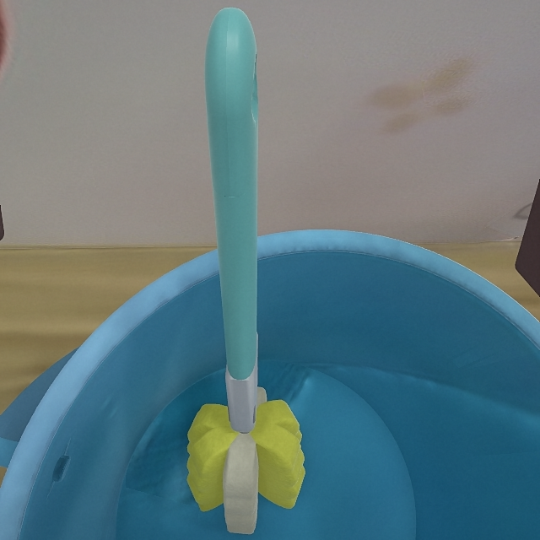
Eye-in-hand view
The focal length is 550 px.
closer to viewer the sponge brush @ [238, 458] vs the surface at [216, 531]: the sponge brush @ [238, 458]
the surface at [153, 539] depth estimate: 27 cm
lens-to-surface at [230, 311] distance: 15 cm
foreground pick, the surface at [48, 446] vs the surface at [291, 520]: the surface at [48, 446]
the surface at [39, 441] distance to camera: 15 cm
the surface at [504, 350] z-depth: 21 cm
